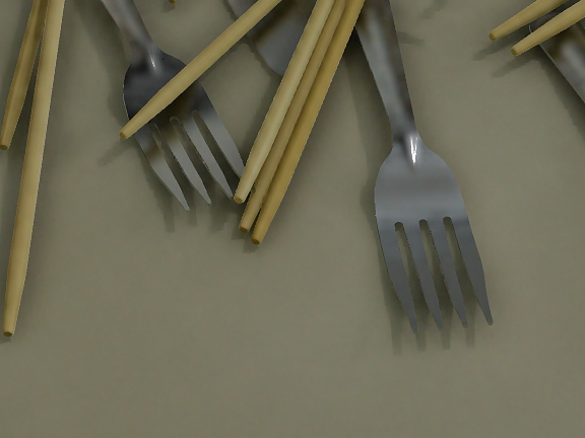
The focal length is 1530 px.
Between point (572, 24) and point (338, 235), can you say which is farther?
point (572, 24)

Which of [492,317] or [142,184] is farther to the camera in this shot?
[142,184]

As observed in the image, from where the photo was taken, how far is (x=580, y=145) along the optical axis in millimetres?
437

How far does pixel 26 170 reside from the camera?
1.382 feet

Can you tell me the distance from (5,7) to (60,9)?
0.03 metres

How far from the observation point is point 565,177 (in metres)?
0.43

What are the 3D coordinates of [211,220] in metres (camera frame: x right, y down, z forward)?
(-0.022, 0.000, 0.419)

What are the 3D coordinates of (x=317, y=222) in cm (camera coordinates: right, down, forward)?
(0.7, 0.1, 41.8)

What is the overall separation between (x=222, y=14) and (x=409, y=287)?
12.6 cm

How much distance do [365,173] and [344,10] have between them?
0.203 feet

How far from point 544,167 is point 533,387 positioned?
0.08 meters

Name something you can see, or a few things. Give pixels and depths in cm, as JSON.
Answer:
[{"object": "wooden chopstick", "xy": [286, 158], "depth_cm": 42.6}, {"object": "silver fork", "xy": [429, 200], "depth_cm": 41.8}]

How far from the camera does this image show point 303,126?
0.43 metres

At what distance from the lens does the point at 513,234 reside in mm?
413

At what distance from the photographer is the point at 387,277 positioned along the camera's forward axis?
40.4cm

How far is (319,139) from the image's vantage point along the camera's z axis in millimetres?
441

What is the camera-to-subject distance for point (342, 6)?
0.47 metres

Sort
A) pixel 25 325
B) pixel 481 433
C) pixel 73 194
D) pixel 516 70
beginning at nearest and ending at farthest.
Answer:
1. pixel 481 433
2. pixel 25 325
3. pixel 73 194
4. pixel 516 70
